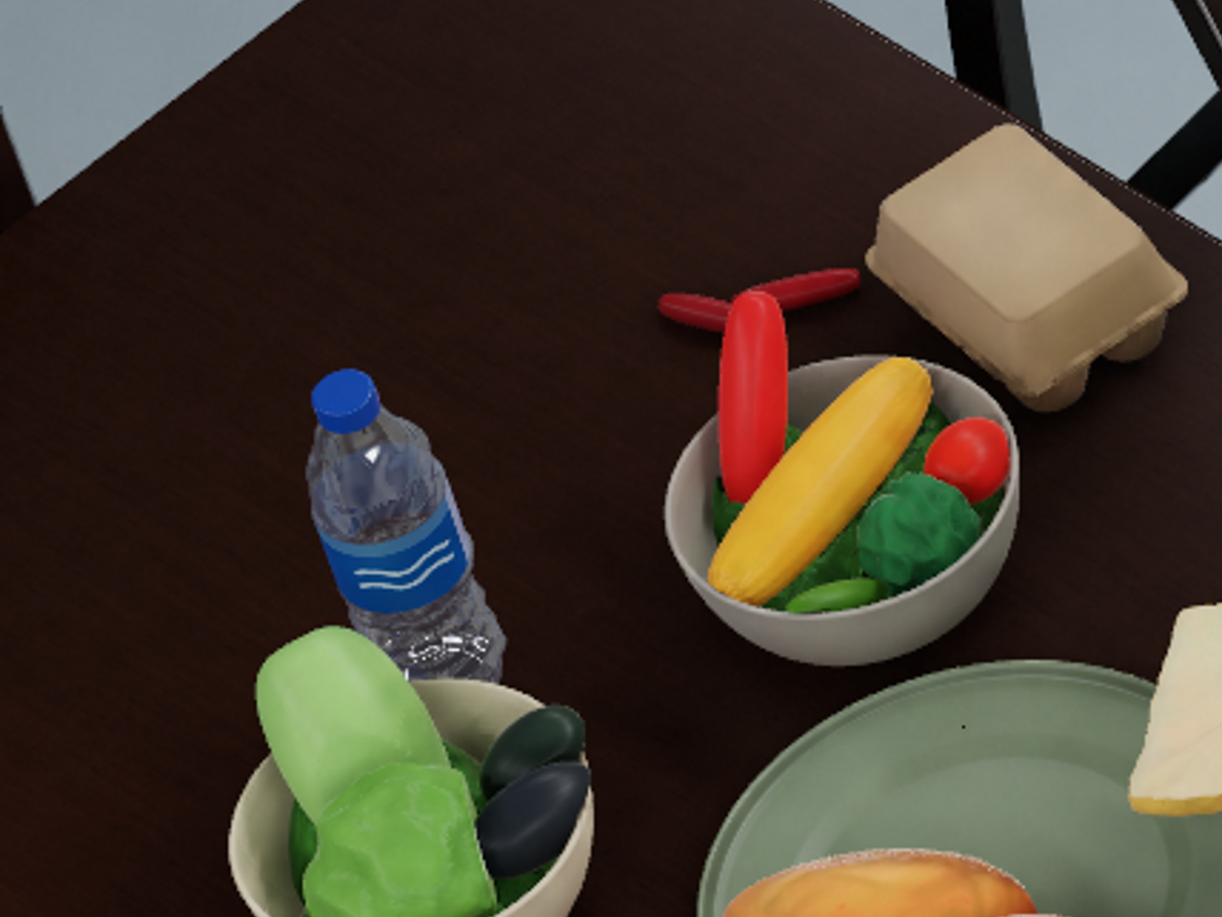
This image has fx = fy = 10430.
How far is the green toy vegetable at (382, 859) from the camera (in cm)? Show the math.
Actual size ≈ 8.4 cm
Edge pixels: (303, 879), (476, 837)
Size in the image = √((476 - 303)² + (879 - 837)²) = 178 px
Distance from the camera = focal length × actual size / size in the image = 10430 × 8.4 / 178 = 492.2 cm
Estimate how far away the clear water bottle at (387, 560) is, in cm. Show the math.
Actual size ≈ 6.5 cm
Edge pixels: (335, 579), (467, 532)
Size in the image = √((467 - 335)² + (579 - 532)²) = 140 px
Distance from the camera = focal length × actual size / size in the image = 10430 × 6.5 / 140 = 484.2 cm
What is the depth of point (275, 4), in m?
6.370
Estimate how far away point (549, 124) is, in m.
5.142
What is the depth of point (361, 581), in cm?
480.6
